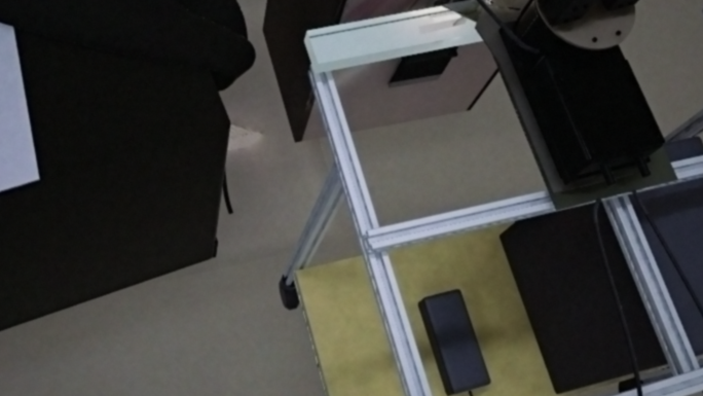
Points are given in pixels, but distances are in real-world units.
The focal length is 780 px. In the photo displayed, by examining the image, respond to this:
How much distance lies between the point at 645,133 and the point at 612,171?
0.050 meters

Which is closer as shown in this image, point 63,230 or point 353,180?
point 353,180

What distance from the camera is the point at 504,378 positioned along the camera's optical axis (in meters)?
1.123

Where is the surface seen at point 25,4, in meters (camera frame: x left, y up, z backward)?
(0.340, 0.201, -0.807)

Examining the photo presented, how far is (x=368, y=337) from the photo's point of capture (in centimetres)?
110.4

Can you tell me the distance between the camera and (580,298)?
1011 mm

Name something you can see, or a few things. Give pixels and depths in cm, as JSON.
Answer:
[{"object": "large black bin", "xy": [2, 196], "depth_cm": 75.8}]

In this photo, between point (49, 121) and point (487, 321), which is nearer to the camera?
point (49, 121)

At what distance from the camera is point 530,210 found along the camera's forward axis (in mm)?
788

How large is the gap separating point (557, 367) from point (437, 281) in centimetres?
20.8

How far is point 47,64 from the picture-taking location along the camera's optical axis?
2.672ft

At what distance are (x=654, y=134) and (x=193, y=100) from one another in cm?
47.2

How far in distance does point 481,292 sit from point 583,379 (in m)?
0.195

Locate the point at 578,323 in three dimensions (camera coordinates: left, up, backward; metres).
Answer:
(-0.299, -0.165, -1.028)

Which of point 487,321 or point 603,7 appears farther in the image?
point 487,321

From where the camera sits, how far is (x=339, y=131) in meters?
0.805

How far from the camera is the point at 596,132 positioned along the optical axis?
2.450 ft

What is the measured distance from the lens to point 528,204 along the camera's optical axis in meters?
0.797
